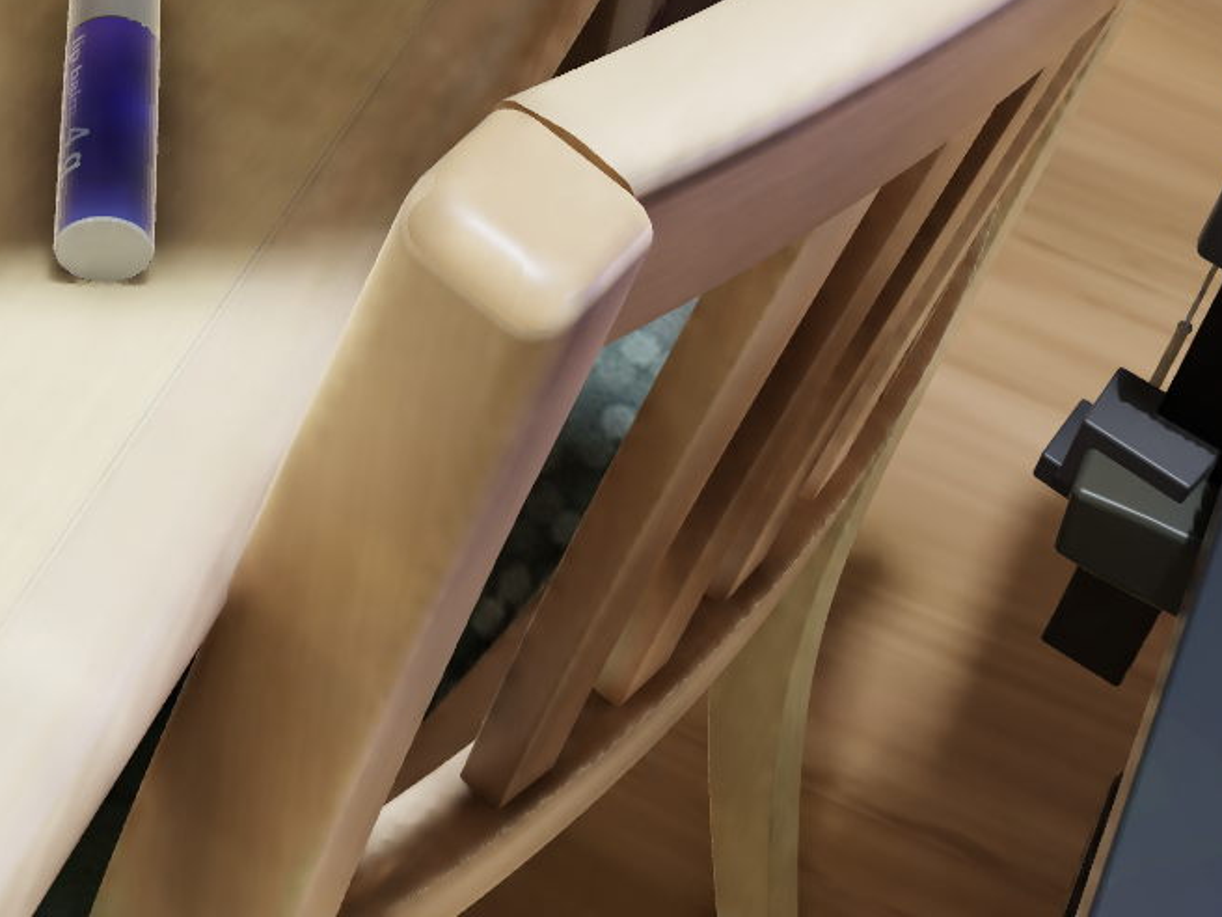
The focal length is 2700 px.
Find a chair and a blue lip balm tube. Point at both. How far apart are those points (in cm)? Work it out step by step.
Chair: at (660, 459), depth ~ 55.6 cm
Blue lip balm tube: at (107, 192), depth ~ 48.6 cm
Gap across the image ~ 11.7 cm
Depth gap = 55.6 - 48.6 = 7.0 cm
Straight-line distance = sqrt(gap across the image**2 + depth gap**2) = sqrt(11.7**2 + 7.0**2) = 13.6 cm
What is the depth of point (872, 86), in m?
0.42
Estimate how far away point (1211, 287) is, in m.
1.64
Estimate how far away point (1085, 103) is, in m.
1.73
